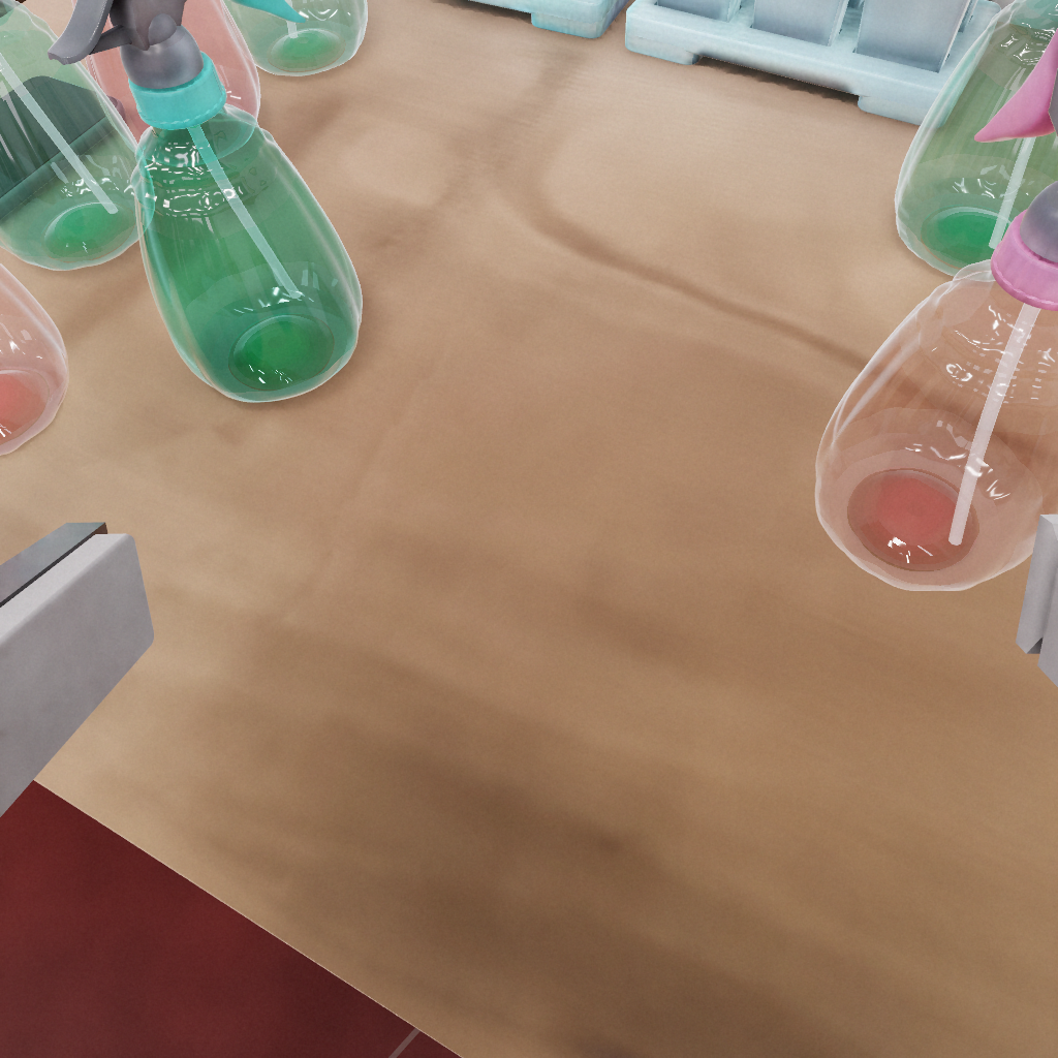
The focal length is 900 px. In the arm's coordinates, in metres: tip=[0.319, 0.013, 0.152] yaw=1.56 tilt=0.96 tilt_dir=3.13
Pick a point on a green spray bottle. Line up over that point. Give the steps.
Green spray bottle: pixel (205, 227)
Where the gripper would land: (581, 963)
Gap right in the picture ≈ -0.139 m
Gap up in the picture ≈ 0.237 m
Picture right, in the arm's axes = (cos(yaw), sin(yaw)) = (cos(1.56), sin(1.56)) = (0.011, 1.000)
Picture up, in the arm's axes = (-sin(yaw), cos(yaw)) = (-1.000, 0.011)
Move = gap right * picture right + gap up * picture up = -0.139 * (0.011, 1.000) + 0.237 * (-1.000, 0.011) = (-0.239, -0.136) m
Goal = tip + move = (0.319, 0.013) + (-0.239, -0.136) = (0.080, -0.123) m
Distance to move = sqrt((-0.239)^2 + (-0.136)^2) = 0.275 m
Lined up to begin with (within 0.02 m)? 0.275 >= 0.02, so no
